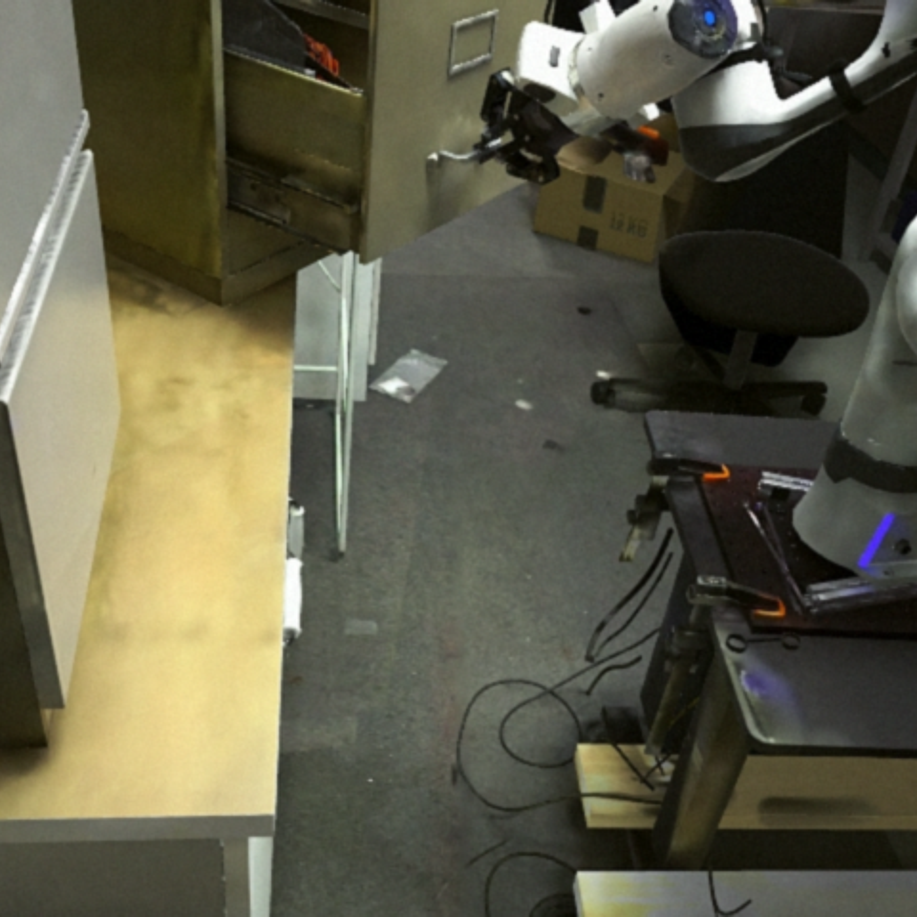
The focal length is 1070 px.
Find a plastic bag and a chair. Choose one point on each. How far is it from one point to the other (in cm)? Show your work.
Plastic bag: pixel (402, 384), depth ≈ 284.4 cm
Chair: pixel (740, 293), depth ≈ 241.7 cm
Gap across the image ≈ 79.9 cm
Depth gap = 284.4 − 241.7 = 42.7 cm
Distance = √(gap across the image² + depth gap²) = √(79.9² + 42.7²) = 90.6 cm
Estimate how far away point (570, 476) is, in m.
2.599
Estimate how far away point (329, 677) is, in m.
2.027
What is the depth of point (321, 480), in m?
2.501
